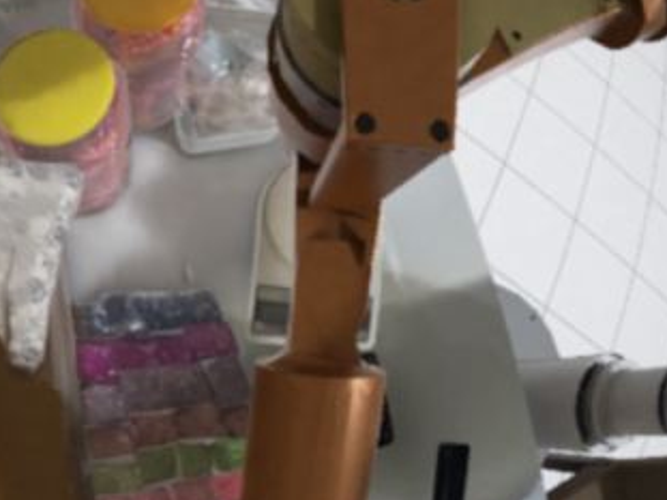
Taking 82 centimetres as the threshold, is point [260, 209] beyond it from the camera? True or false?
false
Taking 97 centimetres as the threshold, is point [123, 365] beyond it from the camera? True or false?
false
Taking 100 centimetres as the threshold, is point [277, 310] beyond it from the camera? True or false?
false
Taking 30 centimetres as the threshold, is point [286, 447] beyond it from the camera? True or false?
false
